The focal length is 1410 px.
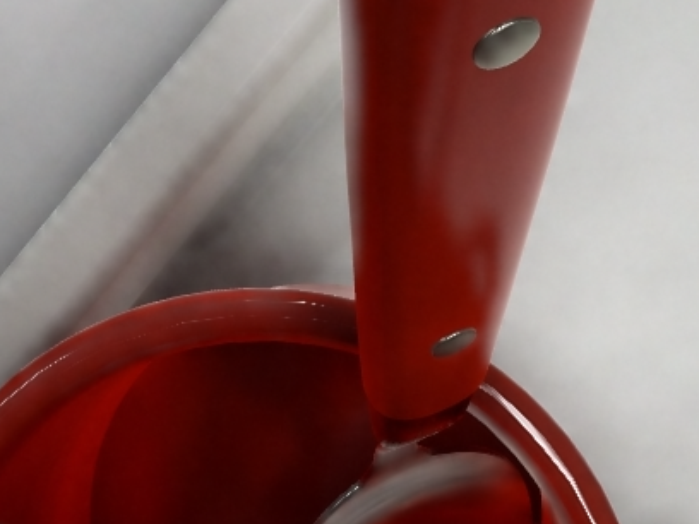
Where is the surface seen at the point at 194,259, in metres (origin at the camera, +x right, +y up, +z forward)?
(-0.026, 0.000, 0.243)

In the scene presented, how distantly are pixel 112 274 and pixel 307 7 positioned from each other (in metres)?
0.05

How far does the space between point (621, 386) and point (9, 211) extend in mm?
110

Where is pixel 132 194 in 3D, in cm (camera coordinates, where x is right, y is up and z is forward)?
(-3.3, 1.0, 21.7)

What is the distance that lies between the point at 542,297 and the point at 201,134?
0.07m

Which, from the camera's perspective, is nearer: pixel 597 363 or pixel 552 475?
pixel 552 475

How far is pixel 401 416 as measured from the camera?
153 millimetres

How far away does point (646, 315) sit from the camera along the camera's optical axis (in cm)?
24.0

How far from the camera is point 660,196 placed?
23.8 cm

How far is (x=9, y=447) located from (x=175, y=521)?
0.08m

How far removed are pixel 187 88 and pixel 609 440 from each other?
9.3 centimetres

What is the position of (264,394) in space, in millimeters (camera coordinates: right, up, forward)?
(-14, -23, 242)

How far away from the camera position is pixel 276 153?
9.46 inches

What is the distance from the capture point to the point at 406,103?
95 millimetres

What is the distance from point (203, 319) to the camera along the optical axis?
164 millimetres

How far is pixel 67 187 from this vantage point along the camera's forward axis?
0.25 metres

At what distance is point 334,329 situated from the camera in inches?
6.44

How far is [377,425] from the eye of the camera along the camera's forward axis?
0.16 metres

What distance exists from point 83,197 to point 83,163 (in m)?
0.03
